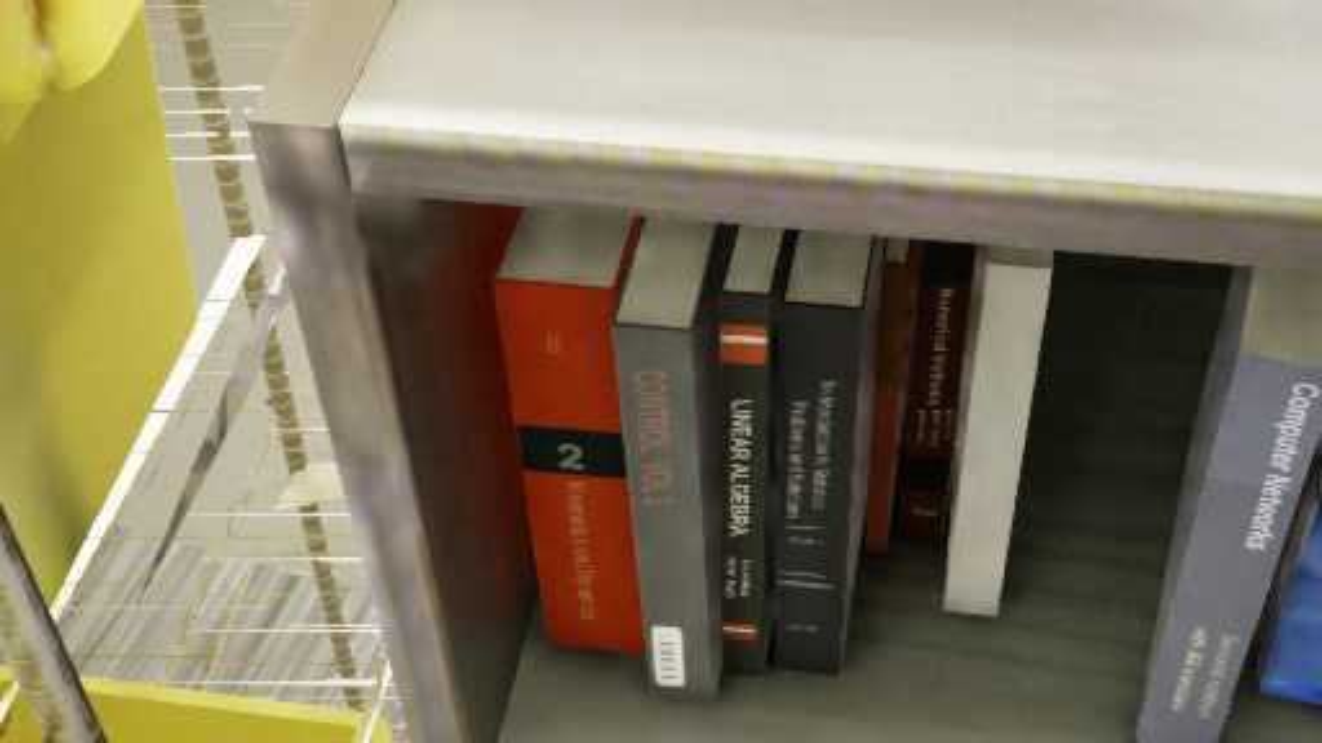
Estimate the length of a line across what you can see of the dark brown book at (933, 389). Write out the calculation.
Physical size: about 2.2 cm
Endpoints: (909, 387), (959, 393)
Apparent size = sqrt((959 - 909)^2 + (393 - 387)^2) = 50 px
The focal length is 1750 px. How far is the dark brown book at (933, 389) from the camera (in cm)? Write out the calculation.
Depth = focal length * physical size / apparent size = 1750 * 2.2 / 50 = 77.0 cm
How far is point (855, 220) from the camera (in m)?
0.498
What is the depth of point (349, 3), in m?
0.547
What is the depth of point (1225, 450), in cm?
62.9
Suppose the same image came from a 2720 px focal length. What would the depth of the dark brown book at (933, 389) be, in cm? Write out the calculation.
Depth = focal length * physical size / apparent size = 2720 * 2.2 / 50 = 119.7 cm
